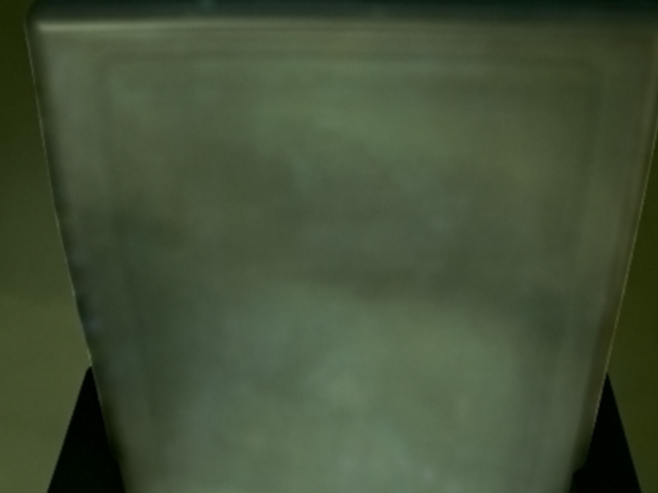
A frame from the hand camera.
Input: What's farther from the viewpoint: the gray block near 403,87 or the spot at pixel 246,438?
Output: The spot at pixel 246,438.
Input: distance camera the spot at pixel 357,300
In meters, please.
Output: 0.090 meters.
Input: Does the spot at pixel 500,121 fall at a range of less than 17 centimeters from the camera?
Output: Yes.
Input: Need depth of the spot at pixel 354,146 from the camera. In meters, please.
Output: 0.079 meters.
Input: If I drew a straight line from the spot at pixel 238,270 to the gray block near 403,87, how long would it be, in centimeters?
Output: 2.4 centimeters.
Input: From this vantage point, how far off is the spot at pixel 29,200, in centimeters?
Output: 18.5 centimeters.
